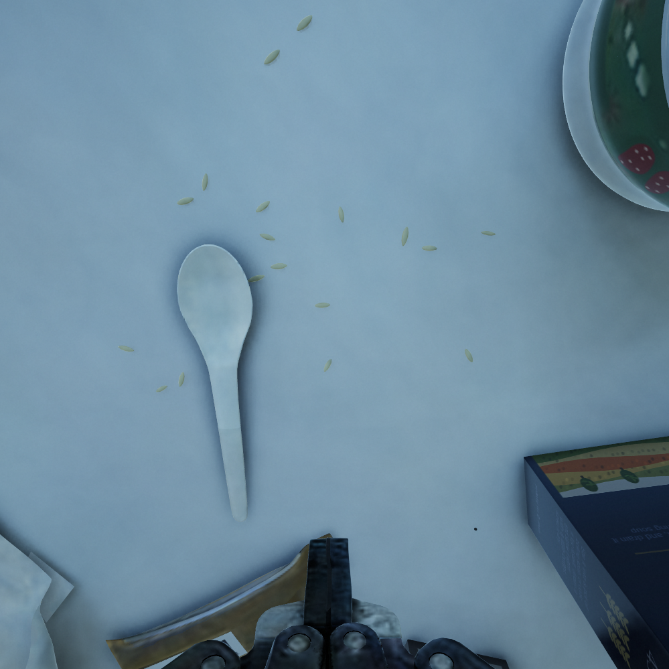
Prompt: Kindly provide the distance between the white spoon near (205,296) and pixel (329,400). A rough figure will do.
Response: roughly 8 centimetres

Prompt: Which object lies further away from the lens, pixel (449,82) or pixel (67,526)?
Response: pixel (67,526)

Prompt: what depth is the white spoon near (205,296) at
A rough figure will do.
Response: roughly 24 centimetres

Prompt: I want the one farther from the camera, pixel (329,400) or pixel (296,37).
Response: pixel (329,400)

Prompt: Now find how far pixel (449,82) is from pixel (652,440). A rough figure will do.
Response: roughly 21 centimetres

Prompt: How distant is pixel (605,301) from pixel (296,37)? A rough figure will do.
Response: roughly 19 centimetres

